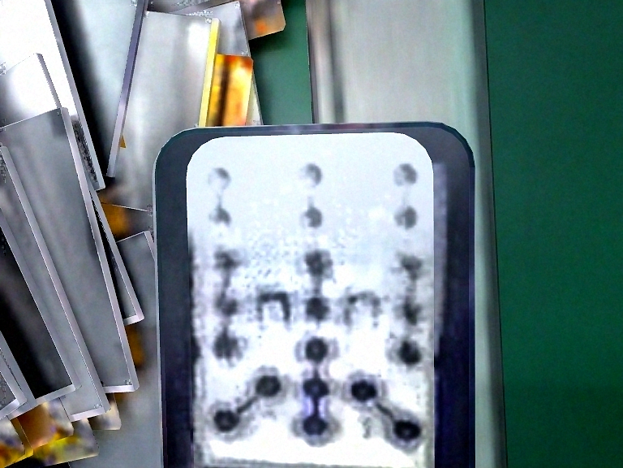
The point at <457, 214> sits 3 inches from the camera.
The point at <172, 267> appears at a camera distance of 3 inches.
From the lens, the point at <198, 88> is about 5 inches away.
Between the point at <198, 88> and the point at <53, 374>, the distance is 3 inches.
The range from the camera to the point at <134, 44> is 5 inches.
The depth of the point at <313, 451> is 3 inches.
